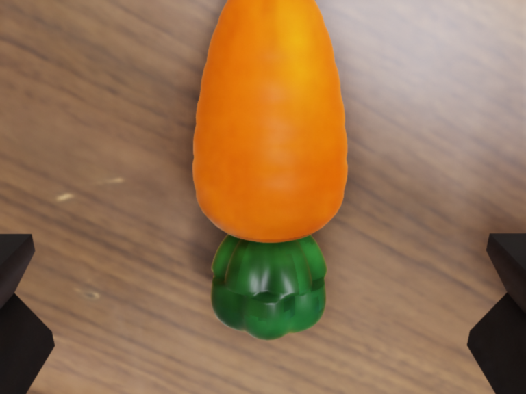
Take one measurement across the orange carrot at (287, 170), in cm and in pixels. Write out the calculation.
Actual size ≈ 3.8 cm
Edge pixels: (192, 170), (347, 170)
Size in the image = 347 - 192 = 155 px
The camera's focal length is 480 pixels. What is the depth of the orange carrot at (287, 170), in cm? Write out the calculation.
Distance from the camera = focal length * actual size / size in the image = 480 * 3.8 / 155 = 11.8 cm
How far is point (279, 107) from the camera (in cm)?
10.3
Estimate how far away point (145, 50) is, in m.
0.14
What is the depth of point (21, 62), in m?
0.14
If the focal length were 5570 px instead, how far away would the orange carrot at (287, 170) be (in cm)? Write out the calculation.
Distance from the camera = focal length * actual size / size in the image = 5570 * 3.8 / 155 = 136.6 cm
